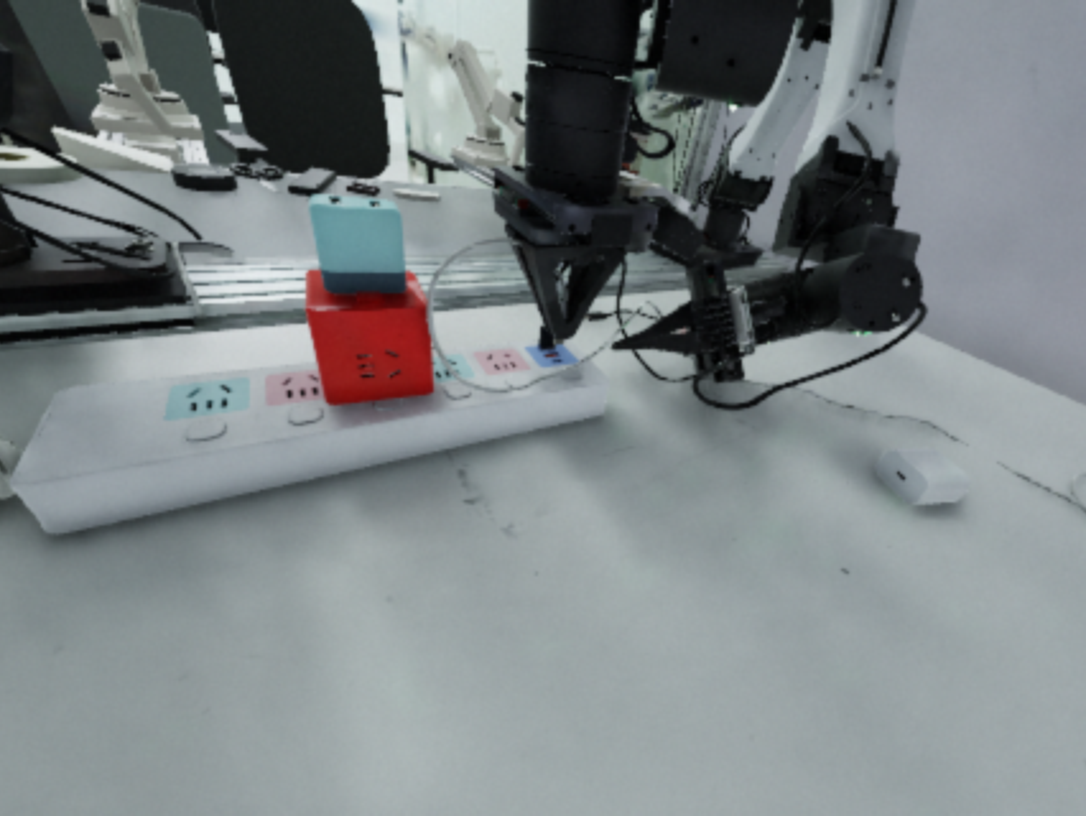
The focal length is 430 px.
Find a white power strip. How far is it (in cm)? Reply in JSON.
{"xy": [177, 439], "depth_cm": 21.1}
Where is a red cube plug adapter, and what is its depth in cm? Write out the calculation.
Location: (396, 348)
Edge pixels: (365, 290), (377, 399)
Size in the image = sqrt((377 - 365)^2 + (399 - 290)^2) = 110 px
Actual size ≈ 6.3 cm
Depth = focal length * actual size / size in the image = 430 * 6.3 / 110 = 24.6 cm
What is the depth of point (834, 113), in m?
0.348
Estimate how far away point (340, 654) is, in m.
0.177
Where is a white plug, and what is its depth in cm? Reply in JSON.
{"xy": [911, 478], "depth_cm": 32.2}
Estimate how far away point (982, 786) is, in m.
0.180
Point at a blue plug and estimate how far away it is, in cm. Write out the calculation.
Location: (376, 238)
Edge pixels: (358, 196), (358, 290)
Size in the image = 290 - 196 = 94 px
Actual size ≈ 4.7 cm
Depth = focal length * actual size / size in the image = 430 * 4.7 / 94 = 21.5 cm
